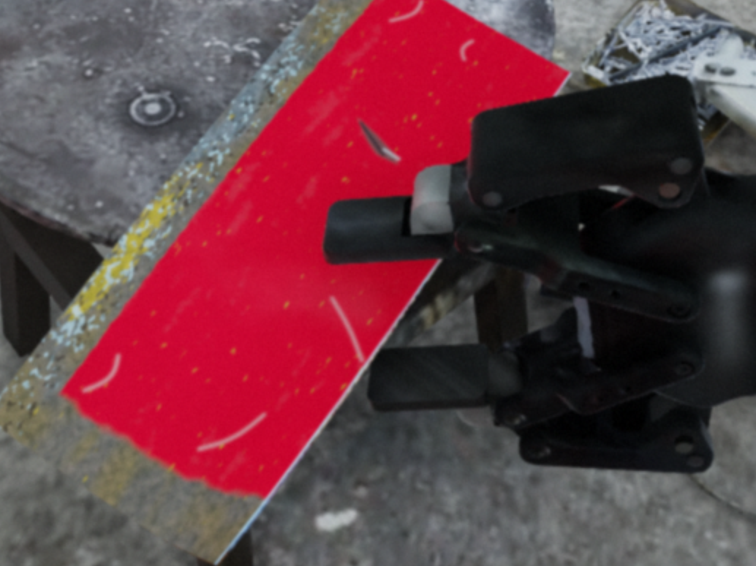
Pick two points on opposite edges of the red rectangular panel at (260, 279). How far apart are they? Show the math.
Real span ≈ 20.8 cm
Opposite edges: (98, 497), (461, 11)
Apparent span = √((461 − 98)² + (497 − 11)²) = 607 px
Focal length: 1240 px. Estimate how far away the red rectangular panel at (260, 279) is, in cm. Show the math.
Depth = focal length × real span ÷ apparent span = 1240 × 20.8 ÷ 607 = 42.5 cm
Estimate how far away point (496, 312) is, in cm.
60.9
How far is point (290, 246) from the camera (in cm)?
39.3
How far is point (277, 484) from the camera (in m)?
0.346
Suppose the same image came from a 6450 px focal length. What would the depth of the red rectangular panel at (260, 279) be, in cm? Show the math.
Depth = focal length × real span ÷ apparent span = 6450 × 20.8 ÷ 607 = 221.0 cm
